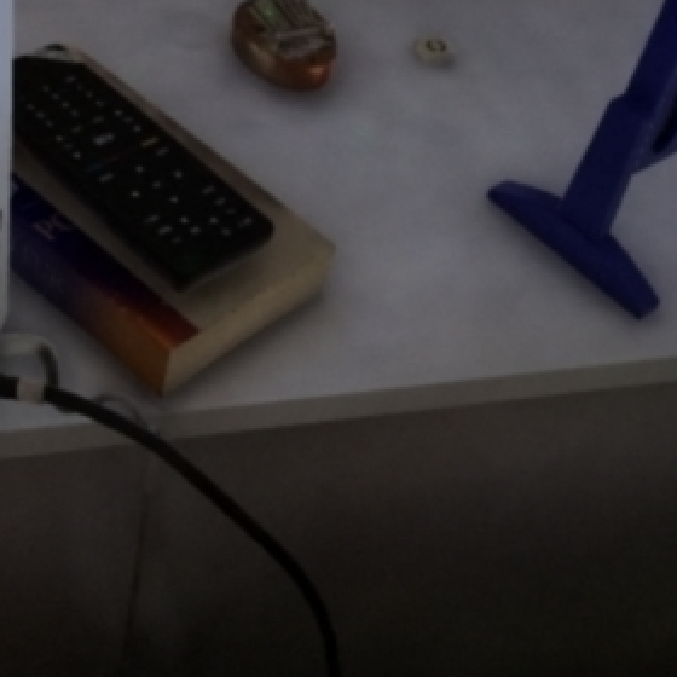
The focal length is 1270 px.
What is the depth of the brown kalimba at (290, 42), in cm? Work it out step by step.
Real size ~ 6.1 cm
Edge pixels: (230, 33), (338, 49)
Apparent size = sqrt((338 - 230)**2 + (49 - 33)**2) = 109 px
Distance from the camera = focal length * real size / apparent size = 1270 * 6.1 / 109 = 71.1 cm
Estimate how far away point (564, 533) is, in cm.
71.1
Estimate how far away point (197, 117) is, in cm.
67.4
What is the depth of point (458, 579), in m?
0.727
